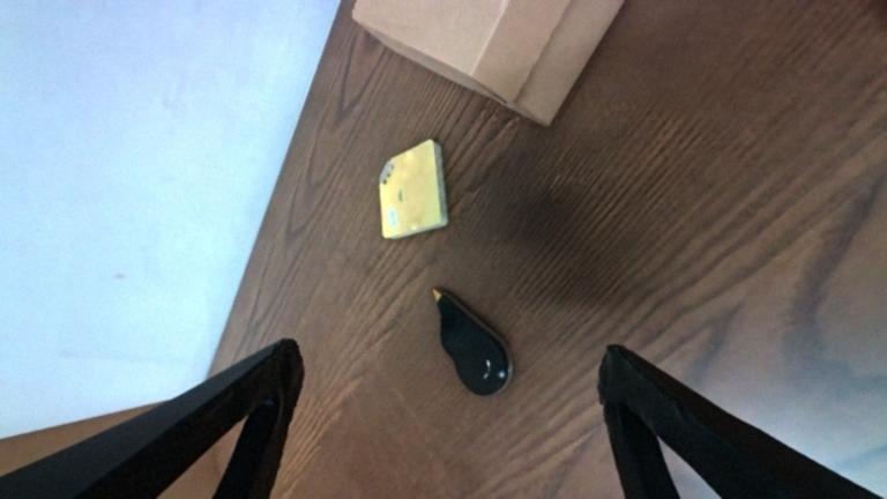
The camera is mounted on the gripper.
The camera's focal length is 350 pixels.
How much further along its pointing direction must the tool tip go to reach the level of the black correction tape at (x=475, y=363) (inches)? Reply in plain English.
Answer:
Counting only the direction the gripper points, the black correction tape is ahead of the jaw tips by 5.0 in.
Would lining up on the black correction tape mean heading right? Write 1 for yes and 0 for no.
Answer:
1
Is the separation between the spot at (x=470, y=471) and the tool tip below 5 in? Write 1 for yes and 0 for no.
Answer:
0
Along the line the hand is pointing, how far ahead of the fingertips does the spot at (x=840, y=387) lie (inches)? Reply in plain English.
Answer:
Depth-wise, along the approach, the spot at (x=840, y=387) lies in front of the fingers by 1.8 in.
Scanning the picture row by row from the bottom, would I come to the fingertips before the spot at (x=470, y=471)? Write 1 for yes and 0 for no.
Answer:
0.
